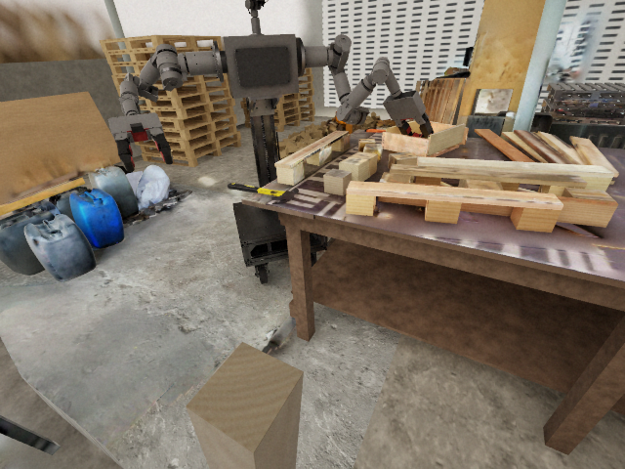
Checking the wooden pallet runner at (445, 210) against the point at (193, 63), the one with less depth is the wooden pallet runner at (445, 210).
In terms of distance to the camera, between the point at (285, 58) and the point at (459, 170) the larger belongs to the point at (285, 58).
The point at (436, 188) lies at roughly 36.4 in from the camera.
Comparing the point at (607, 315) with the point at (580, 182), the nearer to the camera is the point at (580, 182).
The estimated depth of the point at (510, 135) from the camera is 66.1 in.
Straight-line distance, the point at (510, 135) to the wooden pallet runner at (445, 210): 46.1 in.
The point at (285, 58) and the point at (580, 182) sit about 48.3 in from each other.
